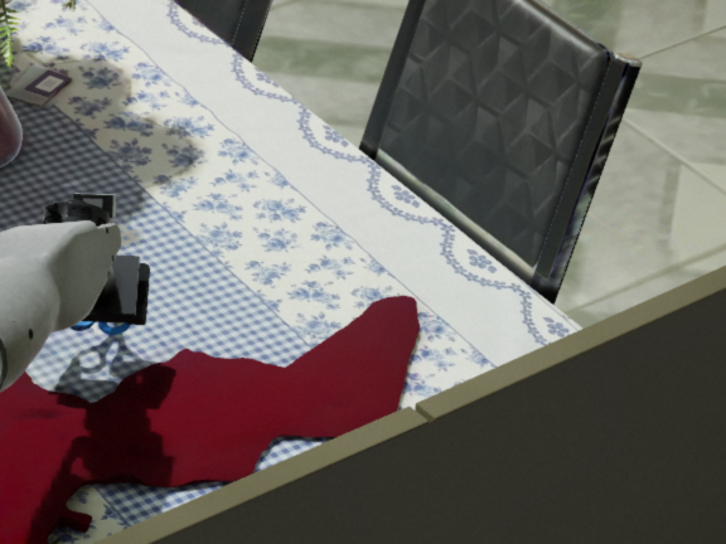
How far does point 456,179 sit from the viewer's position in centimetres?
440.3

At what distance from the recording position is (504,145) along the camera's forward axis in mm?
4333

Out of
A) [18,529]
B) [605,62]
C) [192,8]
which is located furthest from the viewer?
[192,8]

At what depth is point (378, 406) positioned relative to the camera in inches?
152.05

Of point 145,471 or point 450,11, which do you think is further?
point 450,11

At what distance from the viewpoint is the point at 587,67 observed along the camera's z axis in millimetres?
4216

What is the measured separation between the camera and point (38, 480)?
12.237ft

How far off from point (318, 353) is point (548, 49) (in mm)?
545

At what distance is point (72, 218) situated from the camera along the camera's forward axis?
3.680 meters

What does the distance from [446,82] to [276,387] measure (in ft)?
2.176

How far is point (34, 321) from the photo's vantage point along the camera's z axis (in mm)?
3466

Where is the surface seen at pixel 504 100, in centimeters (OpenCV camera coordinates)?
(16.8, -20.3, 432.9)

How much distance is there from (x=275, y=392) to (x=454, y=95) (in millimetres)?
659

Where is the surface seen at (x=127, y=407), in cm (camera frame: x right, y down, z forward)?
(-24.6, 14.2, 384.2)

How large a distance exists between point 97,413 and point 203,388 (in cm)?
12.0

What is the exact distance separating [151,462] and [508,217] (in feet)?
2.420

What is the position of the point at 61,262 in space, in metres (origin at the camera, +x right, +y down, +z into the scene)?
(-0.293, -0.009, 3.560)

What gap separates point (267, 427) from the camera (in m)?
3.825

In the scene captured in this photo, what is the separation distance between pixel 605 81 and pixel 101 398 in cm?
73.8

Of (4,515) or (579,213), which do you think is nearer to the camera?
(4,515)

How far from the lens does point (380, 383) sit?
389.4 centimetres

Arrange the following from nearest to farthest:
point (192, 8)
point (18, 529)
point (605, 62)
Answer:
point (18, 529)
point (605, 62)
point (192, 8)
